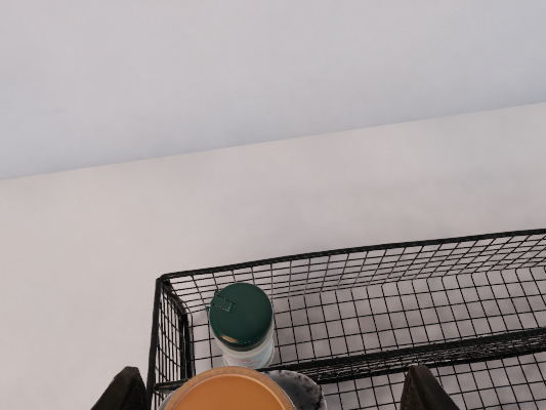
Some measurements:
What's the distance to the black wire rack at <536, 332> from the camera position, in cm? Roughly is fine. 23
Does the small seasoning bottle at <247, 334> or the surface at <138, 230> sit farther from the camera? surface at <138, 230>
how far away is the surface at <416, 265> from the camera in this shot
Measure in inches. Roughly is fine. 16
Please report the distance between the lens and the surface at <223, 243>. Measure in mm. 428
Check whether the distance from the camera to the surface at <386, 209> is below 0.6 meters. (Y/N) Y
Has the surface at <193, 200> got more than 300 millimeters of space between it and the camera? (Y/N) Y
